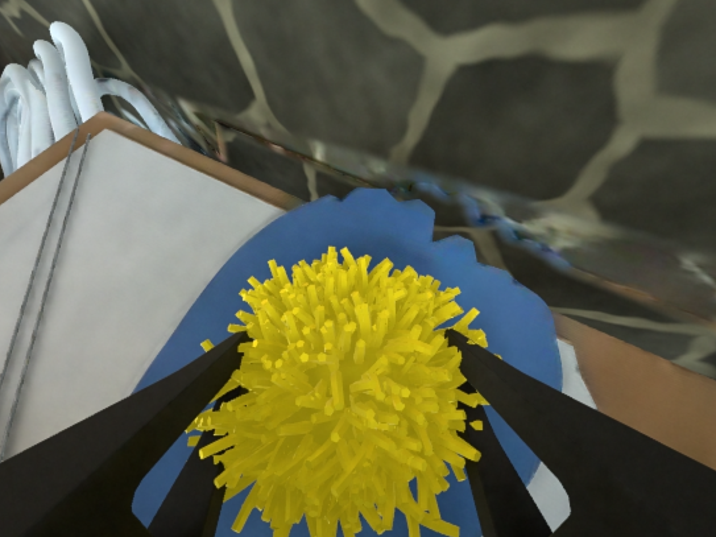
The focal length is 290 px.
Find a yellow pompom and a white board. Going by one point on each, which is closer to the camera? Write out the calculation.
Yellow pompom: pixel (323, 393), depth ≈ 8.7 cm
White board: pixel (85, 362), depth ≈ 16.4 cm
Depths: 8.7 < 16.4
Answer: yellow pompom
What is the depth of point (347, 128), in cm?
30.9
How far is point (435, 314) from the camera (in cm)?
10.4
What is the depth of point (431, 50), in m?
0.214
